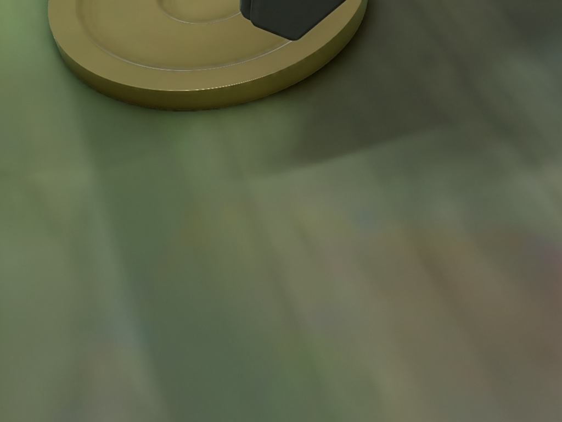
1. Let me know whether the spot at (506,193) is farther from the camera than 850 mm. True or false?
False
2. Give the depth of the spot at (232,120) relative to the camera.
377 mm
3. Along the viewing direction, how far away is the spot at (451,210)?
341 mm
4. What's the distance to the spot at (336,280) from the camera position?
328 mm
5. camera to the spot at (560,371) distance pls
300 mm
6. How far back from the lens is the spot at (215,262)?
337 mm
